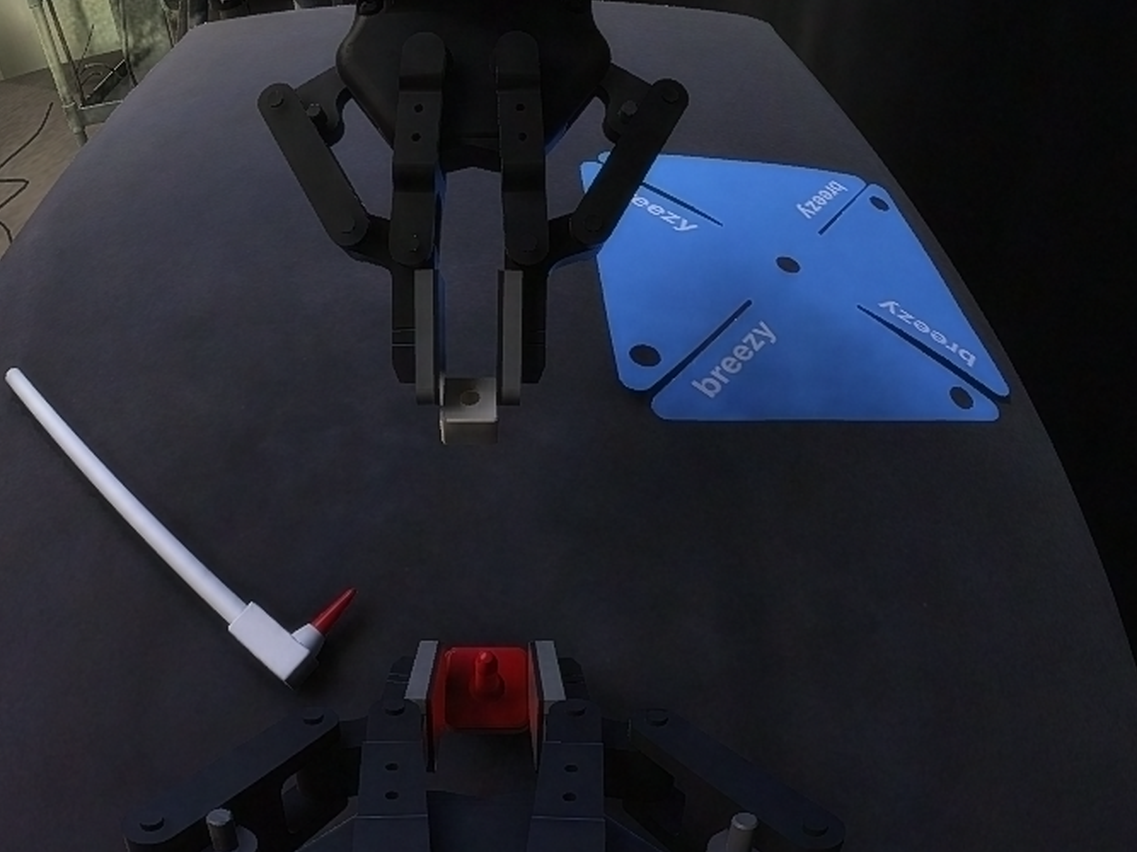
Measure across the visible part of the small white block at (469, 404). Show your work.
Actual span: about 1.9 cm
Opposite edges: (469, 378), (469, 444)
Span in the image = 444 - 378 = 66 px
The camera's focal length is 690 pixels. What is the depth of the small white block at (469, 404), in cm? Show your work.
Distance from the camera = focal length * actual span / span in the image = 690 * 1.9 / 66 = 19.9 cm
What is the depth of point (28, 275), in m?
0.34
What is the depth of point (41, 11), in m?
1.04
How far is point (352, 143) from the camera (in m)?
0.41
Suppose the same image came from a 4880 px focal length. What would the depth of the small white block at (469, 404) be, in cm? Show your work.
Distance from the camera = focal length * actual span / span in the image = 4880 * 1.9 / 66 = 140.5 cm
